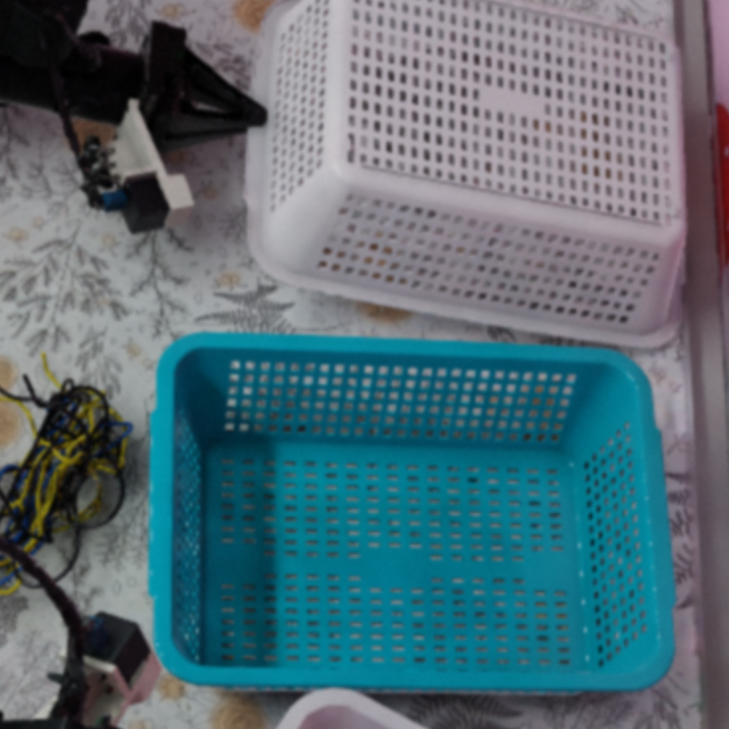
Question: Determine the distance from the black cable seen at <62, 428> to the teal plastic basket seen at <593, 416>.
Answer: About 39 cm apart.

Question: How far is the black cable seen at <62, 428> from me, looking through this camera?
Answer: The black cable seen at <62, 428> sits about 159 cm away.

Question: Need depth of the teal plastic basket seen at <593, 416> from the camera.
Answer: Looks like 169 cm.

